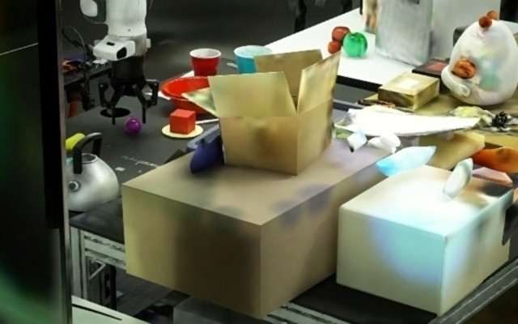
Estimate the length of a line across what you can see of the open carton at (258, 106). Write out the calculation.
Physical span ≈ 25.6 cm
Endpoints: (189, 99), (332, 115)
Span in pixels = √((332 − 189)² + (115 − 99)²) = 144 px
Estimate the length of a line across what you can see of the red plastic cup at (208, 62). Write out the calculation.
Physical span ≈ 6.7 cm
Endpoints: (192, 62), (218, 62)
Span in pixels = 218 − 192 = 26 px
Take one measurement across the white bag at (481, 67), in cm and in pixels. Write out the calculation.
Physical span ≈ 19.6 cm
Endpoints: (450, 92), (515, 42)
Span in pixels = √((515 − 450)² + (92 − 42)²) = 82 px
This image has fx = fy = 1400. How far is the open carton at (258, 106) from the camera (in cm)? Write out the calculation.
Depth = focal length × physical span / span in pixels = 1400 × 25.6 / 144 = 248.9 cm
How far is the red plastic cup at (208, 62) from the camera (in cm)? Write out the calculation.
Depth = focal length × physical span / span in pixels = 1400 × 6.7 / 26 = 360.8 cm
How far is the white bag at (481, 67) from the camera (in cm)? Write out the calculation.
Depth = focal length × physical span / span in pixels = 1400 × 19.6 / 82 = 334.6 cm
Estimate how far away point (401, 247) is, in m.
2.288
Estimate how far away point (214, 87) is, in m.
2.413
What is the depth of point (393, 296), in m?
2.326
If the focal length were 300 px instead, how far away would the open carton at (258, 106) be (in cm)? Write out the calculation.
Depth = focal length × physical span / span in pixels = 300 × 25.6 / 144 = 53.3 cm
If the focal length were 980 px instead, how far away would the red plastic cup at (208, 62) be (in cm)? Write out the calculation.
Depth = focal length × physical span / span in pixels = 980 × 6.7 / 26 = 252.5 cm
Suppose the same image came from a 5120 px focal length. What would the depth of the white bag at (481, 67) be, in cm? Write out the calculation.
Depth = focal length × physical span / span in pixels = 5120 × 19.6 / 82 = 1223.8 cm
